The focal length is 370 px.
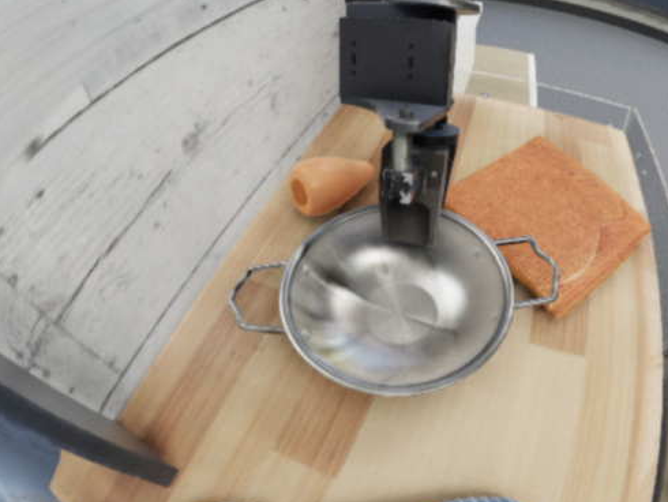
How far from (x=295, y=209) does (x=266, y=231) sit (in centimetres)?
2.3

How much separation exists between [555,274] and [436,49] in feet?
0.342

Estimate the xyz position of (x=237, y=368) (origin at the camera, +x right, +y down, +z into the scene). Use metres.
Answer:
(-0.045, 0.056, 0.166)

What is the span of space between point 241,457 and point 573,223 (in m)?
0.209

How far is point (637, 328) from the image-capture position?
5.67 inches

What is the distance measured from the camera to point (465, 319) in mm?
159

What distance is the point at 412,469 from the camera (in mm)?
128

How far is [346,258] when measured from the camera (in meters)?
0.186

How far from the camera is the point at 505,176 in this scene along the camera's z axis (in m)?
0.210

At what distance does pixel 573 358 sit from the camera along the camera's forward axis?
5.66 inches

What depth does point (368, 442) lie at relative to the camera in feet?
0.452

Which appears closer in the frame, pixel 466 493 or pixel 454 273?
pixel 466 493

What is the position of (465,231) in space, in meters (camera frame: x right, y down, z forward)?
(0.061, -0.009, 0.166)

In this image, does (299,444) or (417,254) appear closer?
(299,444)

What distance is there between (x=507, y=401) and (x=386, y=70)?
14.6 centimetres

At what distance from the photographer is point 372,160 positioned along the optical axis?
0.817ft

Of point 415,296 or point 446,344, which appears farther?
point 415,296
